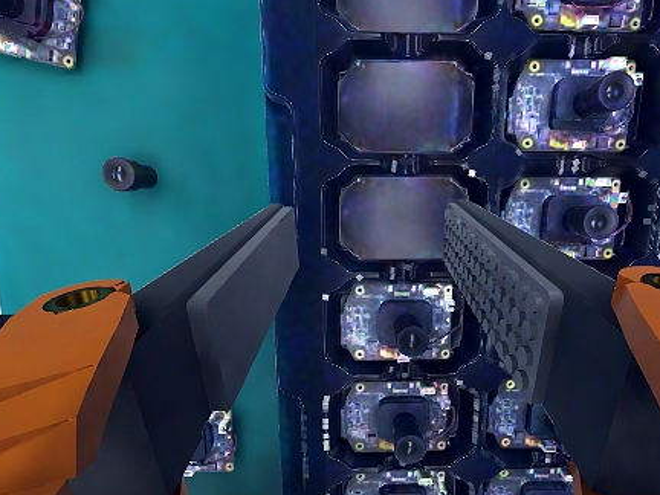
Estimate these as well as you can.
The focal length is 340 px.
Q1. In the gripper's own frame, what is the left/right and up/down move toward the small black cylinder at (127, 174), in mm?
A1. left by 104mm, up by 14mm

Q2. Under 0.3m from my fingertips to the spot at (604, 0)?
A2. yep

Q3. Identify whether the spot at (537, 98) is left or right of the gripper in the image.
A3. right

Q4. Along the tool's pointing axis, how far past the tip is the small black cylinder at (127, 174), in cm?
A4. 4cm

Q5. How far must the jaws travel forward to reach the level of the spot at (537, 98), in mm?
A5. 60mm

